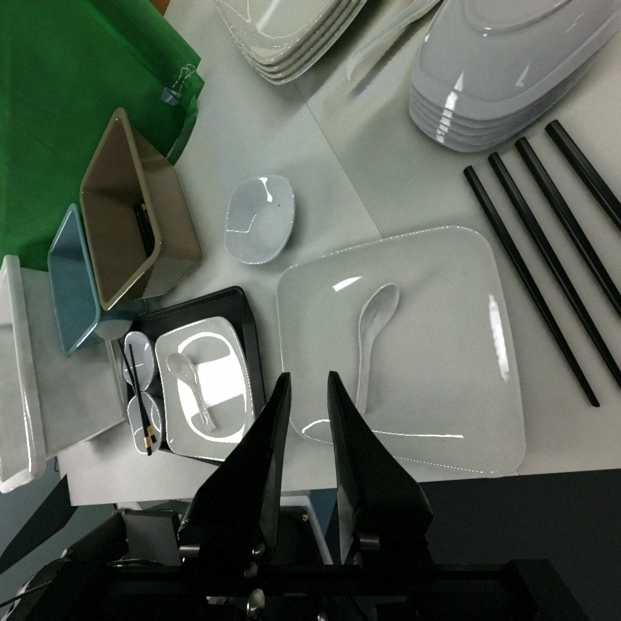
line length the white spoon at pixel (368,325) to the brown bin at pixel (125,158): 0.571 meters
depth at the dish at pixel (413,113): 0.194 meters
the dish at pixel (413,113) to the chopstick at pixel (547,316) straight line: 0.240 meters
